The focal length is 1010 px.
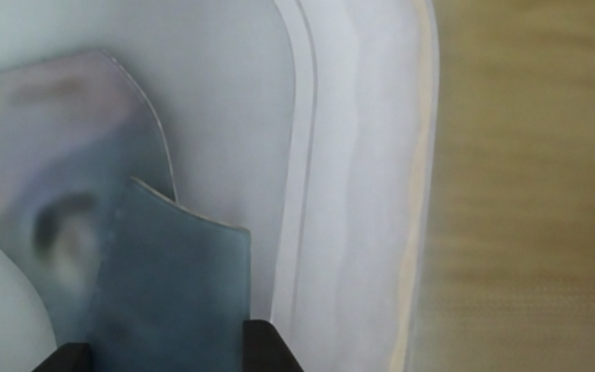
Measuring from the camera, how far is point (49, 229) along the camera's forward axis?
144 mm

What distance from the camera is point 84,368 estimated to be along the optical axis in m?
0.107

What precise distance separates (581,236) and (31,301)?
0.119 metres

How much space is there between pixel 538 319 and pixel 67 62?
12.3 cm

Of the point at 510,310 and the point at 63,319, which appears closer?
the point at 63,319

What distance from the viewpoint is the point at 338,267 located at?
0.489ft

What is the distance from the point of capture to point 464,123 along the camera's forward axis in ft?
0.697

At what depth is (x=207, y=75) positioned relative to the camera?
0.145 m

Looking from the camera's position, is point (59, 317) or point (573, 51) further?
point (573, 51)

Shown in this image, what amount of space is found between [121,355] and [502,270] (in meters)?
0.122

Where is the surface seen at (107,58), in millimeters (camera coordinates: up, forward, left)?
(18, 140, 27)

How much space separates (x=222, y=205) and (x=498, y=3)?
90mm

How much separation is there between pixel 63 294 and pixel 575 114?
11.7 centimetres

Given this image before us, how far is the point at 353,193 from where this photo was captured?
0.147 m

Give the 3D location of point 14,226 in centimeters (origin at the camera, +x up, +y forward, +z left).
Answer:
(-0.6, 14.4, 4.1)

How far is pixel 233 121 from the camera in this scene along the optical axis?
0.479 ft

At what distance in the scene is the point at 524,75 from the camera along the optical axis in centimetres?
21.1

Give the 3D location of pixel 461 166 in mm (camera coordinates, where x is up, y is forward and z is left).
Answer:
(4, 214, -34)

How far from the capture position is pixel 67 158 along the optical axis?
0.142m

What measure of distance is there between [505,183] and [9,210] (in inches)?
4.36
